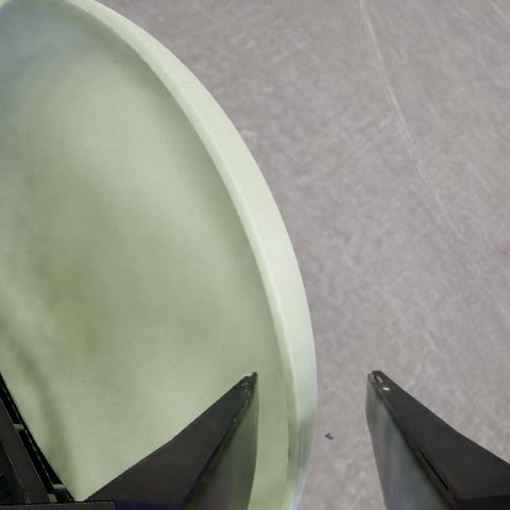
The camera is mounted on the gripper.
What distance is the spot at pixel (x=290, y=146) from the robot's fingertips? Round it. Tell me briefly. My estimate: 22 centimetres.
What 3D move, in the hand's own frame, puts the fingertips on the spot at pixel (x=81, y=445)? Round it. Tell me briefly. Estimate: 10 centimetres to the left, 8 centimetres down and 8 centimetres forward.
